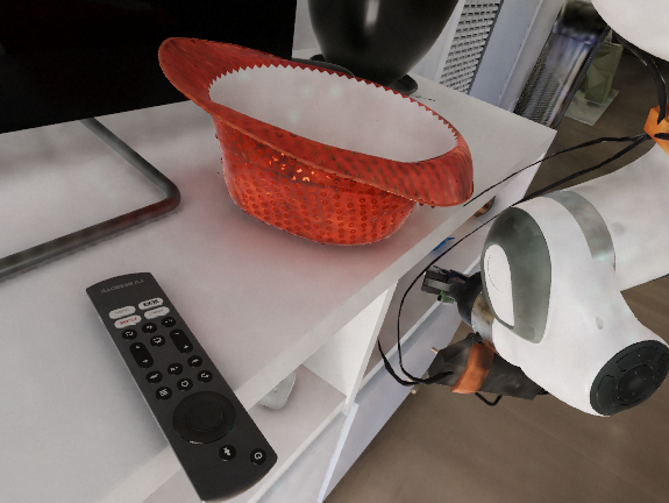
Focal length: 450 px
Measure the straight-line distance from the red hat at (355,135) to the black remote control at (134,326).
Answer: 28.5 centimeters
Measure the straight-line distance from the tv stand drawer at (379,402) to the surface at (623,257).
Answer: 40.1 centimeters
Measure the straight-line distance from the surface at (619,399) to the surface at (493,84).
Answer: 229.8 centimeters
